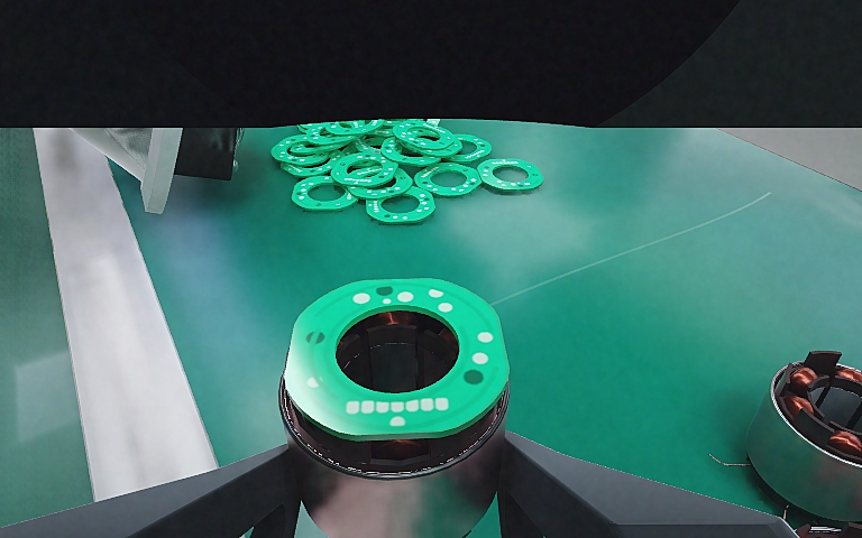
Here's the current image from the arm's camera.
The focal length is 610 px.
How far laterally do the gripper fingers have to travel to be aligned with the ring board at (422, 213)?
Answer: 0.2 centimeters to the right
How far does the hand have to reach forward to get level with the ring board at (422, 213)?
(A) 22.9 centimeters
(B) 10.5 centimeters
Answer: A
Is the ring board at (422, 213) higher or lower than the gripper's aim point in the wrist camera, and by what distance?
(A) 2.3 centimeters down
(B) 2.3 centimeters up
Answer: B
